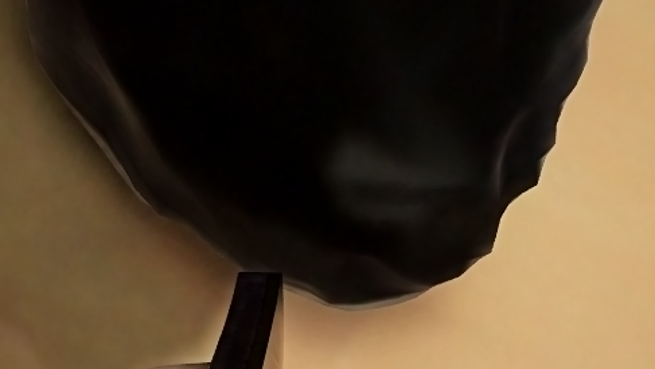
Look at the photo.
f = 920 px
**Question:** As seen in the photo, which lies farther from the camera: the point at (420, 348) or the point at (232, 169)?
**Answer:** point at (420, 348)

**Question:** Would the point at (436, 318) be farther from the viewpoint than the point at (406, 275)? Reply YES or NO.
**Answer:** YES

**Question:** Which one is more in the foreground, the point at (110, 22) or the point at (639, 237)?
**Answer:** point at (110, 22)

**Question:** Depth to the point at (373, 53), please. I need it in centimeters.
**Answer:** 17.8

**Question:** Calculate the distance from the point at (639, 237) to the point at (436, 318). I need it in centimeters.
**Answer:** 8.2

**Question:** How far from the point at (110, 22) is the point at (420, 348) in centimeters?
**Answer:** 13.0

